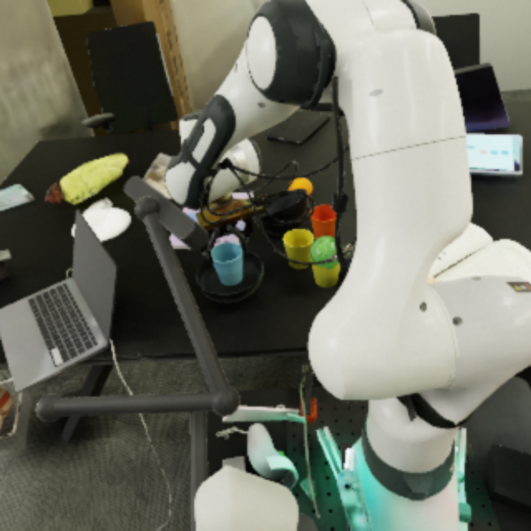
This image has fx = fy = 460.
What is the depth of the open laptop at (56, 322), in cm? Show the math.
Physical size ≈ 34.5 cm
Edges: (11, 379), (110, 255)
Size in pixels = sqrt((110 - 11)^2 + (379 - 255)^2) = 159 px
Distance = focal length * physical size / size in pixels = 460 * 34.5 / 159 = 99.8 cm
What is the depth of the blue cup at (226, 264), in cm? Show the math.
Physical size ≈ 10.5 cm
Edges: (226, 242), (226, 284)
Size in pixels = 284 - 242 = 42 px
Distance = focal length * physical size / size in pixels = 460 * 10.5 / 42 = 115.0 cm
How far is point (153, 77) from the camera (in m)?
2.44
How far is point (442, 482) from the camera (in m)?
0.58
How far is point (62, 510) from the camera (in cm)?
150.9
